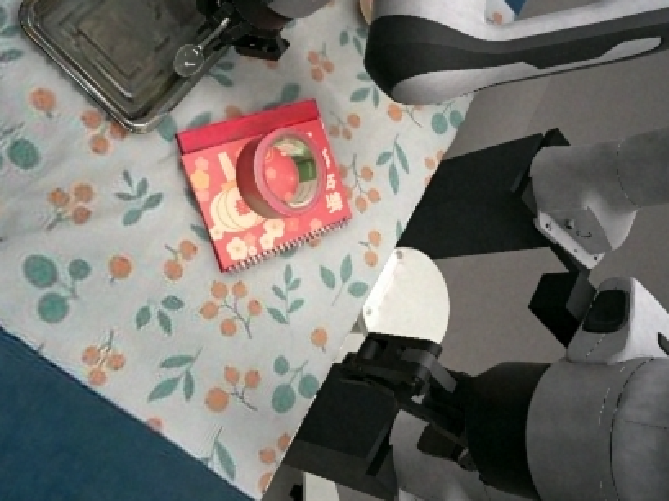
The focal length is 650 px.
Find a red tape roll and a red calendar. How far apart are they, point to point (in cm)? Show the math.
Red tape roll: at (262, 197), depth: about 74.6 cm
Red calendar: at (211, 169), depth: about 76.3 cm
Gap across the image: about 6.9 cm
Depth gap = 76.3 - 74.6 = 1.7 cm
Straight-line distance = sqrt(gap across the image^2 + depth gap^2) = sqrt(6.9^2 + 1.7^2) = 7.1 cm
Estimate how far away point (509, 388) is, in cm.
35.2
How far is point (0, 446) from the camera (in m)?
0.624
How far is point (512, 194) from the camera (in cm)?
106.4
